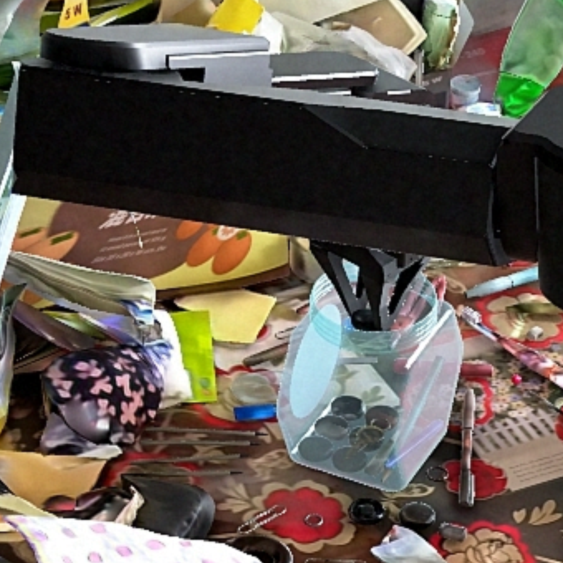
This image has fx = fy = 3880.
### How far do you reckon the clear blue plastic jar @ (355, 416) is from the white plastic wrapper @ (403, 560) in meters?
~0.11 metres

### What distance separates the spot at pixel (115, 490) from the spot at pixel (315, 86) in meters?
~0.37 metres

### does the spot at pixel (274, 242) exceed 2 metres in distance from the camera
yes

